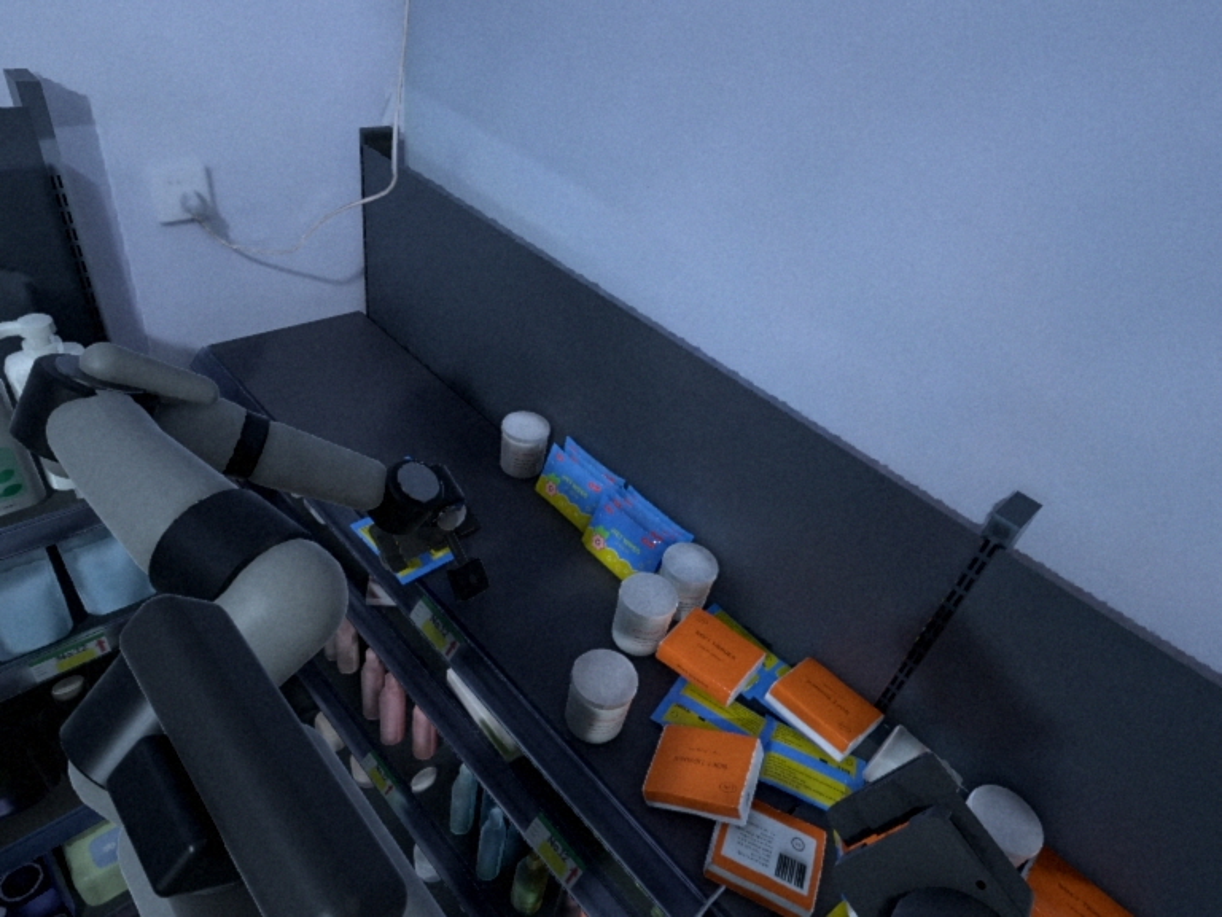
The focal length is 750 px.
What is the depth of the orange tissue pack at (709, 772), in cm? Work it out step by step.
Physical size ~ 11.2 cm
Opposite edges: (652, 760), (755, 783)
Size in pixels = sqrt((755 - 652)**2 + (783 - 760)**2) = 106 px
Depth = focal length * physical size / size in pixels = 750 * 11.2 / 106 = 79.2 cm
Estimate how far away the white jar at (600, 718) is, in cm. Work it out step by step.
Physical size ~ 6.5 cm
Opposite edges: (566, 710), (622, 724)
Size in pixels = sqrt((622 - 566)**2 + (724 - 710)**2) = 58 px
Depth = focal length * physical size / size in pixels = 750 * 6.5 / 58 = 84.1 cm
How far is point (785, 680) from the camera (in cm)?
90.0
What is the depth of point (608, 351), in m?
1.038
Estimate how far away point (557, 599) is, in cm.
101.8
